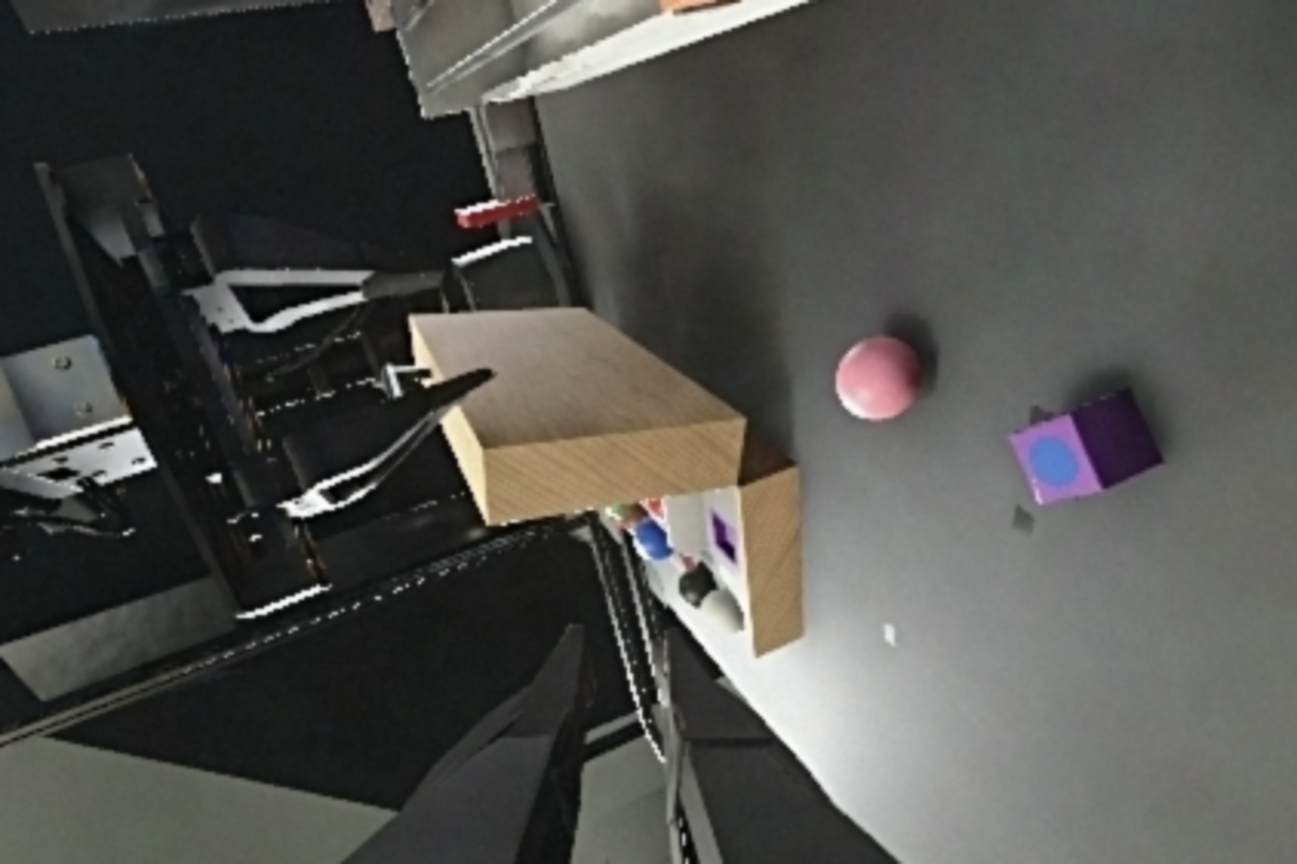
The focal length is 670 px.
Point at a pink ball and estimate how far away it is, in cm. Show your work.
Position in the image: (889, 367)
Endpoints: (879, 338), (879, 417)
Size in pixels = 417 - 338 = 79 px
Actual size ≈ 2.8 cm
Depth = focal length × actual size / size in pixels = 670 × 2.8 / 79 = 23.7 cm
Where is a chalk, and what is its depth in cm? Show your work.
Position in the image: (1080, 450)
Endpoints: (1069, 410), (1103, 488)
Size in pixels = √((1103 - 1069)² + (488 - 410)²) = 85 px
Actual size ≈ 2.2 cm
Depth = focal length × actual size / size in pixels = 670 × 2.2 / 85 = 17.3 cm
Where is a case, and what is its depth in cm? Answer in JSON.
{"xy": [582, 419], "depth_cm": 31.8}
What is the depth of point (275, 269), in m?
0.219
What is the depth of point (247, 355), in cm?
73.3
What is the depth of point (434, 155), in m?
0.711
